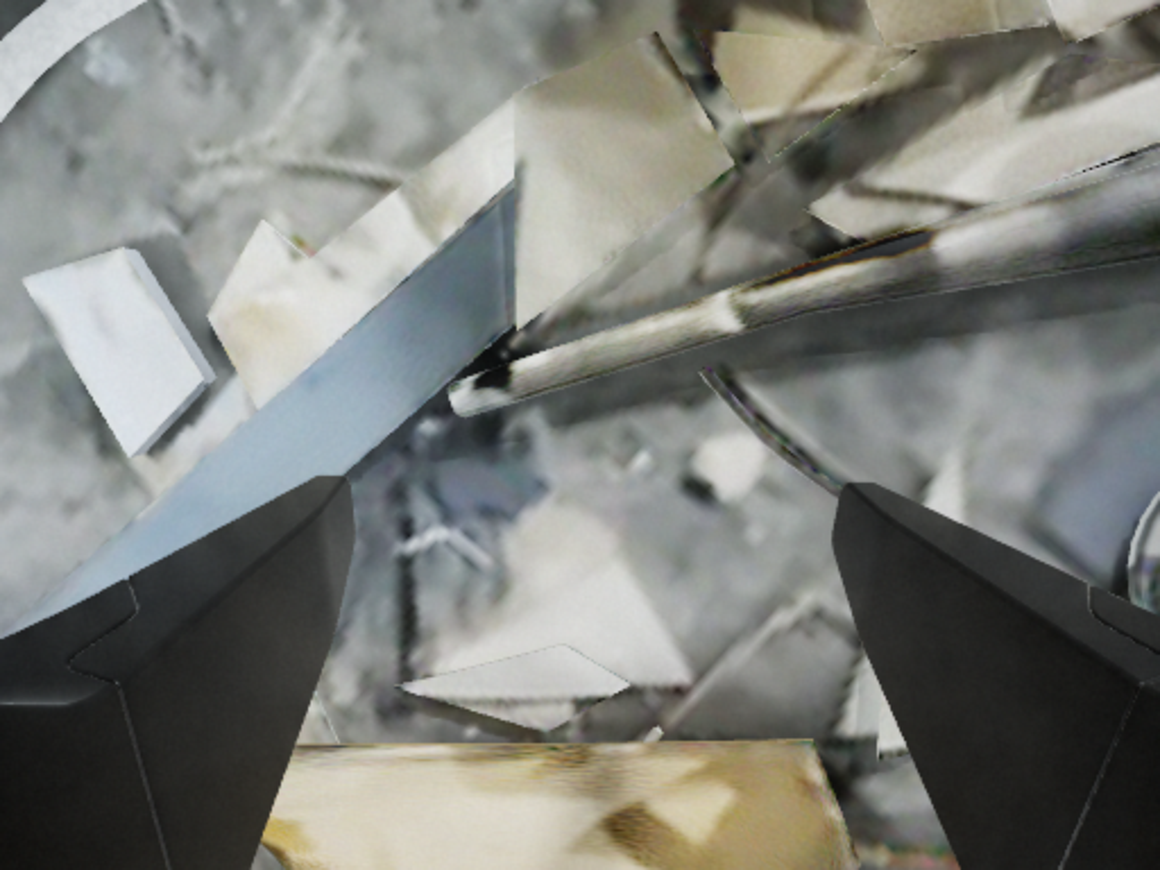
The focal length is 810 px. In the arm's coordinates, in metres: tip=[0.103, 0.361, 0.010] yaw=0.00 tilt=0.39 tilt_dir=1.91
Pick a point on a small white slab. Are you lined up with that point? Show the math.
Small white slab: pixel (96, 316)
Going straight down, the gripper lands at: (616, 467)
Error right in the image ≈ -0.107 m
Error up in the image ≈ 0.030 m
Image right, in the arm's axes = (cos(yaw), sin(yaw)) = (cos(0.00), sin(0.00)) = (1.000, 0.000)
Image up, in the arm's axes = (-sin(yaw), cos(yaw)) = (0.000, 1.000)
Move = error right · image right + error up · image up = -0.107 · (1.000, 0.000) + 0.030 · (0.000, 1.000) = (-0.107, 0.030) m
Goal = tip + move = (0.103, 0.361) + (-0.107, 0.030) = (-0.004, 0.391) m
Length of the move = √((-0.107)² + 0.030²) = 0.111 m
Lined up (within 0.02 m)? 0.111 ≥ 0.02, so no
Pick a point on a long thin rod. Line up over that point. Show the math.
Long thin rod: pixel (1079, 214)
Going straight down, the gripper lands at: (616, 467)
Error right in the image ≈ 0.085 m
Error up in the image ≈ 0.051 m
Image right, in the arm's axes = (cos(yaw), sin(yaw)) = (cos(0.00), sin(0.00)) = (1.000, 0.000)
Image up, in the arm's axes = (-sin(yaw), cos(yaw)) = (0.000, 1.000)
Move = error right · image right + error up · image up = 0.085 · (1.000, 0.000) + 0.051 · (0.000, 1.000) = (0.085, 0.051) m
Goal = tip + move = (0.103, 0.361) + (0.085, 0.051) = (0.188, 0.412) m
Length of the move = √(0.085² + 0.051²) = 0.099 m
Lined up before moving (within 0.02 m)? 0.099 ≥ 0.02, so no
